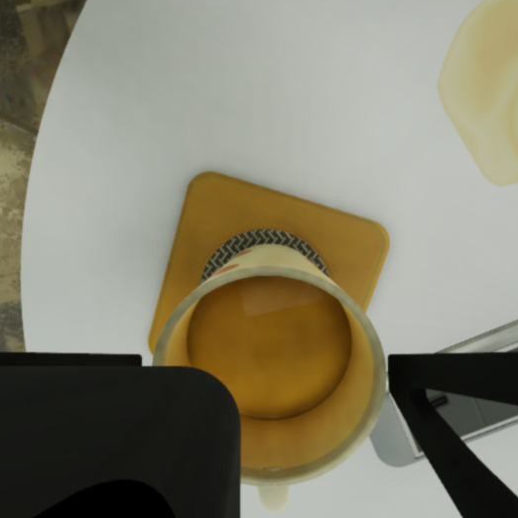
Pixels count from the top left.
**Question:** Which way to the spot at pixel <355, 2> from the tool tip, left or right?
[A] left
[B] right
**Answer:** [B]

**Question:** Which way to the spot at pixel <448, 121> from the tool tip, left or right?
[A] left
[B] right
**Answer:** [B]

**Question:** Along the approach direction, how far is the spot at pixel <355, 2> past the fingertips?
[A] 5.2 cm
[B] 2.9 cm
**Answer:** [A]

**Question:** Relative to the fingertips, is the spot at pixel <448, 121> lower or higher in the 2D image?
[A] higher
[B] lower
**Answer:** [A]

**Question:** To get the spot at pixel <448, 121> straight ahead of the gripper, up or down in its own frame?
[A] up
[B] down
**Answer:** [A]

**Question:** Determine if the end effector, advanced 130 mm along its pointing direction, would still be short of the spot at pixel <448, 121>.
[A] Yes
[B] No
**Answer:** [B]

